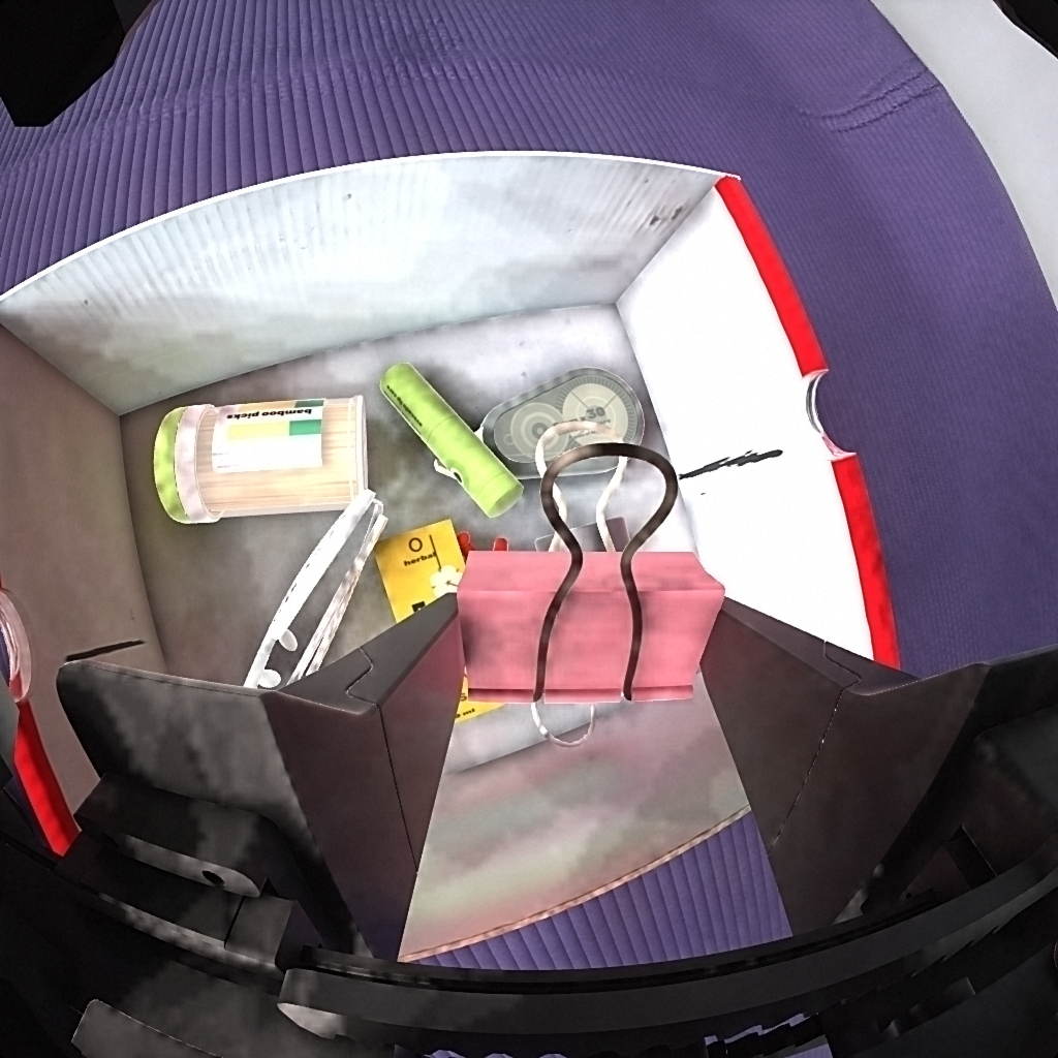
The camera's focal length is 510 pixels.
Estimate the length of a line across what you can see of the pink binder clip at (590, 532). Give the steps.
True span ~ 6.3 cm
Endpoints: (590, 421), (590, 702)
Span in pixels = 702 - 421 = 281 px
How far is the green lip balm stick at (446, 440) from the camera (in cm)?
20.2
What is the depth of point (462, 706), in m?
0.179
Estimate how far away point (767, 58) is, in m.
0.330
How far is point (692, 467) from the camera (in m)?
0.231
